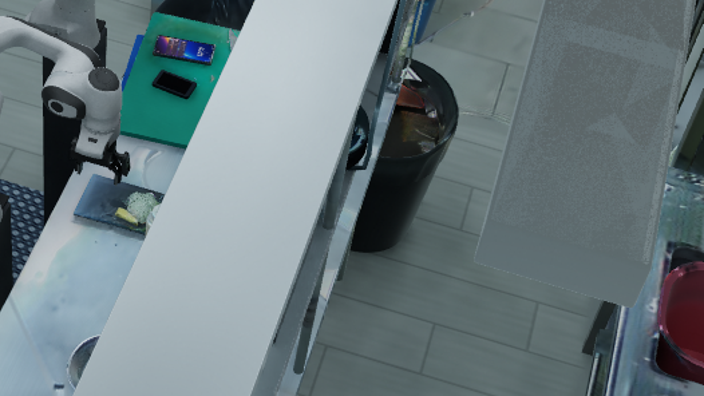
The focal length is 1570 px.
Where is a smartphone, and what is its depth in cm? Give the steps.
Location: (198, 48)
Edges: (155, 44), (214, 55)
Size in the image = √((214 − 155)² + (55 − 44)²) = 60 px
Actual size ≈ 16.7 cm
Distance = focal length × actual size / size in the image = 1570 × 16.7 / 60 = 437.0 cm
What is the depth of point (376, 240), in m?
5.068
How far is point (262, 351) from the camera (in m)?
2.614
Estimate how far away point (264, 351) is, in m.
2.615
